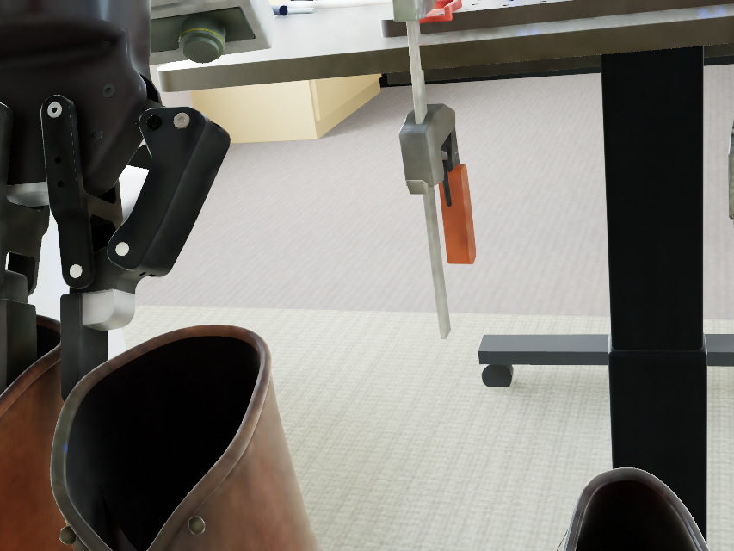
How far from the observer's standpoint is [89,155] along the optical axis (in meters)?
0.337

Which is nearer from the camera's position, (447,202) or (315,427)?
(447,202)

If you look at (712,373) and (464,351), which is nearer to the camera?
(712,373)

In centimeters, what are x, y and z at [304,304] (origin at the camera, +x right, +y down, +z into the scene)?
(-14.4, 6.6, 217.2)

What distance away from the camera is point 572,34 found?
59.8 centimetres

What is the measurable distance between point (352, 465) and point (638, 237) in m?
0.900

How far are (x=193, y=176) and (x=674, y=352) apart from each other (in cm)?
53.7

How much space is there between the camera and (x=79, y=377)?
0.327 meters

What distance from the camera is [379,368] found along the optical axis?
1835 mm

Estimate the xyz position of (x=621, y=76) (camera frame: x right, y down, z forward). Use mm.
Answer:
(184, -144, 693)

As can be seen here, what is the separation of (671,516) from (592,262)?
189.5 cm

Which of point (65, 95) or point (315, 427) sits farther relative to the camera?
point (315, 427)

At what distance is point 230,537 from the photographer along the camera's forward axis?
0.862ft

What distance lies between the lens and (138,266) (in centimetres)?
32.6

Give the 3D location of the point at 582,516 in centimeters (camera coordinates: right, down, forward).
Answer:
(7.6, 8.6, 34.0)

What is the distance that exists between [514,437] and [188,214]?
128.3 cm

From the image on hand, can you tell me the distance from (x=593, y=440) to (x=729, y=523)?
0.267 metres

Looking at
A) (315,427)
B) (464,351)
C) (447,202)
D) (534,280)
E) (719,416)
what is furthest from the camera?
(534,280)

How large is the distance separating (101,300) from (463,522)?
1.117 meters

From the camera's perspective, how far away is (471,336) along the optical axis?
1.916 metres

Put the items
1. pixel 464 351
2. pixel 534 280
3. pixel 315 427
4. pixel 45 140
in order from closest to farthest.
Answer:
pixel 45 140 < pixel 315 427 < pixel 464 351 < pixel 534 280

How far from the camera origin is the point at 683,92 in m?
0.687

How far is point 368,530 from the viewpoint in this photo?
54.16 inches
